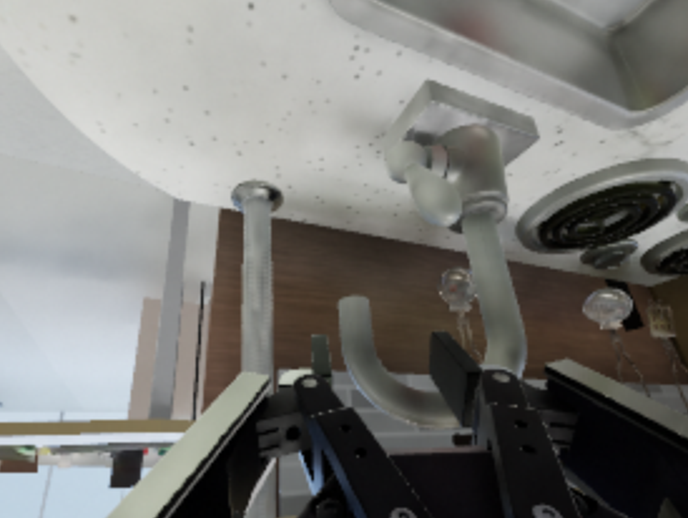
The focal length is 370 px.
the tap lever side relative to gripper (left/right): right
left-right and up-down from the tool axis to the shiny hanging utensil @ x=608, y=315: right: 28.0 centimetres / down: 6.6 centimetres
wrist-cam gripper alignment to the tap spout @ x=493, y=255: right: 7.5 centimetres / up: 2.9 centimetres
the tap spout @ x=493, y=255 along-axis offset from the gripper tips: 5.8 centimetres
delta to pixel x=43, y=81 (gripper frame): left: 18.4 centimetres / up: 12.4 centimetres / forward: 9.3 centimetres
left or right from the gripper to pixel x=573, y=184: right
